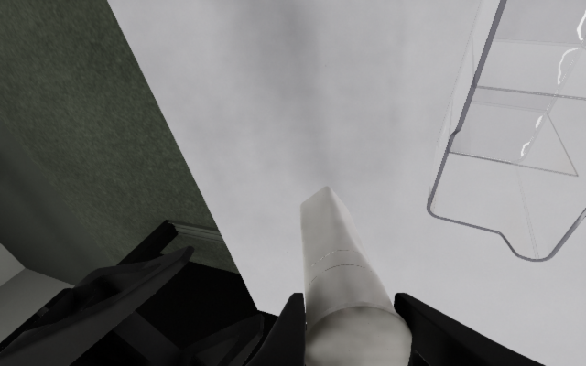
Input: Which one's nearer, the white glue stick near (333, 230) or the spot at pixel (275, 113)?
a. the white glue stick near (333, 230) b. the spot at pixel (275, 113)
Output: a. the white glue stick near (333, 230)
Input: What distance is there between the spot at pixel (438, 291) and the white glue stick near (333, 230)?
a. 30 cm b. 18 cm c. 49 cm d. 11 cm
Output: a. 30 cm
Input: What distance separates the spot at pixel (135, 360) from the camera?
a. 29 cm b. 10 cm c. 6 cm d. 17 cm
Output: d. 17 cm
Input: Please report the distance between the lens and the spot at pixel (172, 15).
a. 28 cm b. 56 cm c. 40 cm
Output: a. 28 cm
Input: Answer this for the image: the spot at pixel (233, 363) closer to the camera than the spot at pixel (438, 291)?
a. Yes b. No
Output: a. Yes
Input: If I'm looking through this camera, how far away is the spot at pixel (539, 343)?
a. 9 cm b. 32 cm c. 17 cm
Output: b. 32 cm
